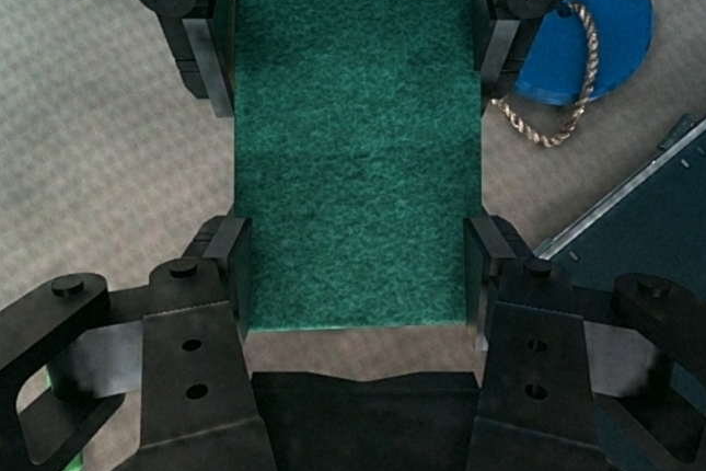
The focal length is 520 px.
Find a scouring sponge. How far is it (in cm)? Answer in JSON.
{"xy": [324, 205], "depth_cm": 12.2}
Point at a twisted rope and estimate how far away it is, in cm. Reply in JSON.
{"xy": [592, 36], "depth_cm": 29.0}
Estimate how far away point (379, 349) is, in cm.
28.3
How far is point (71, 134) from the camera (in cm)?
30.0
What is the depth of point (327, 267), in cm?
12.0
